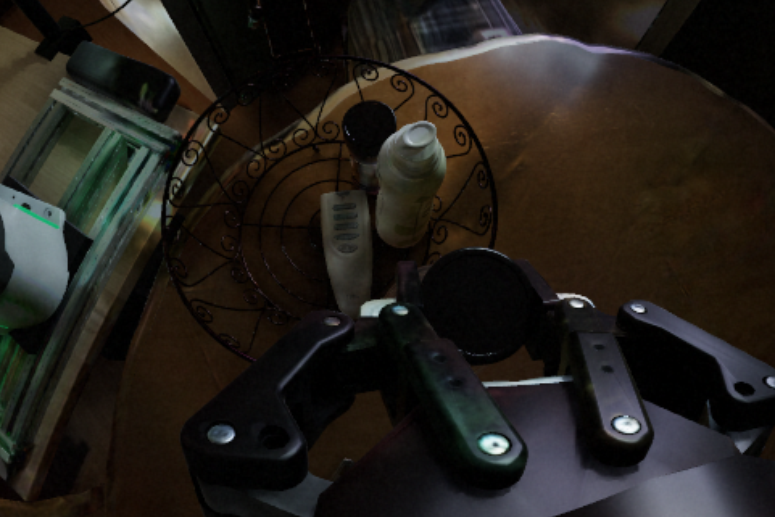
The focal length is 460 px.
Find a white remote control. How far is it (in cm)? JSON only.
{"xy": [348, 282], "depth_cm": 44.2}
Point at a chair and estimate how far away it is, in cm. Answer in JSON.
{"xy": [416, 24], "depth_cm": 96.0}
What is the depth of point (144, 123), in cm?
55.0
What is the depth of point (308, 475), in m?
0.072
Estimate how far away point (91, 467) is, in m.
1.049
